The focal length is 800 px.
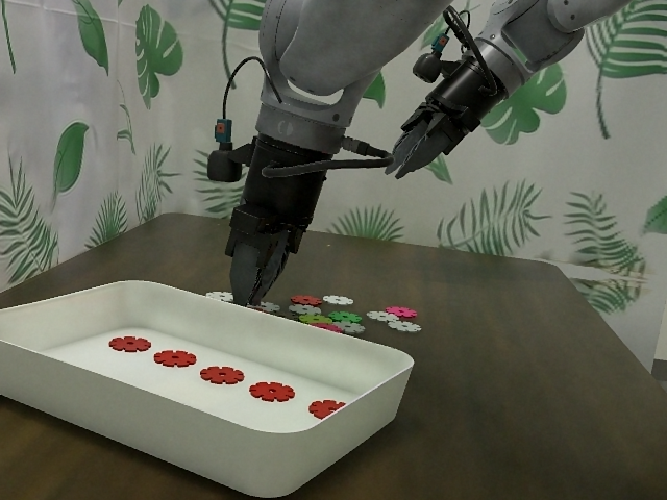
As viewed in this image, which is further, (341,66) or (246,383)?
(341,66)

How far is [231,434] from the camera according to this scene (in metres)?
0.420

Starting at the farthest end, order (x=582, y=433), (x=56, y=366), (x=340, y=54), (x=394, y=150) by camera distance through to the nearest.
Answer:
1. (x=394, y=150)
2. (x=340, y=54)
3. (x=582, y=433)
4. (x=56, y=366)

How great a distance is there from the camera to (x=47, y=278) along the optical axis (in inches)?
31.27

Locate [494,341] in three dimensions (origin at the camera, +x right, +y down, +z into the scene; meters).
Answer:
(0.153, 0.087, 0.766)

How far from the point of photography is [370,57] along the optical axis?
0.595m

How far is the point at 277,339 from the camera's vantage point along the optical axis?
60.9 cm

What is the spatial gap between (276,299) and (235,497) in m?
0.401

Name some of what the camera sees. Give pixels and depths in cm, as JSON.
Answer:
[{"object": "red snowflake block", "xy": [210, 373], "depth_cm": 58.3}, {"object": "white storage tray", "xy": [244, 445], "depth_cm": 41.7}]

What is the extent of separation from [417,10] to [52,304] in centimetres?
33.7

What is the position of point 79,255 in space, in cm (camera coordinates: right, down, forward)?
(-28.4, 0.6, 90.1)

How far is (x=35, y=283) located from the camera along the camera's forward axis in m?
0.772

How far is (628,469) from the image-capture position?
0.519m

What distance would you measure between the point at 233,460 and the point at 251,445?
17 mm

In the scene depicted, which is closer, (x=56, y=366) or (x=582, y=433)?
(x=56, y=366)

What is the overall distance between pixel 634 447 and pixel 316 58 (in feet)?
1.203

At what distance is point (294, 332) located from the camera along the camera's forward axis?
0.603 metres

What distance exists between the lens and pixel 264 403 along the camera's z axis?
54.6 cm
